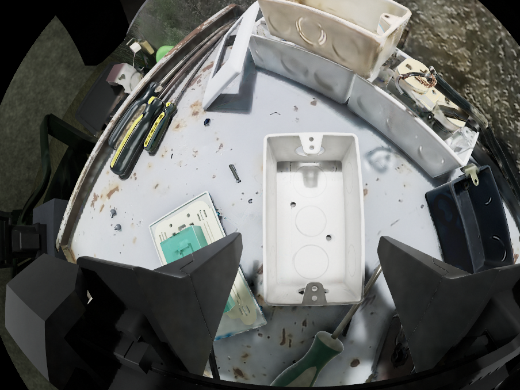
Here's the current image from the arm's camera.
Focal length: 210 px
Which one are the fingertips closer to: the black cord at (469, 110) or the white wall box at (301, 233)? The white wall box.
In the wrist cam view, is the cream wall box at (315, 15) up or down from where the gripper points, and by how much? Up 14.0 centimeters.
is the large black yellow screwdriver at (134, 136) on the gripper's right side
Yes or no? No.
Along the hand's up/down axis, how far is the large black yellow screwdriver at (134, 136) from the gripper's pointing line? Up 6.9 centimeters.
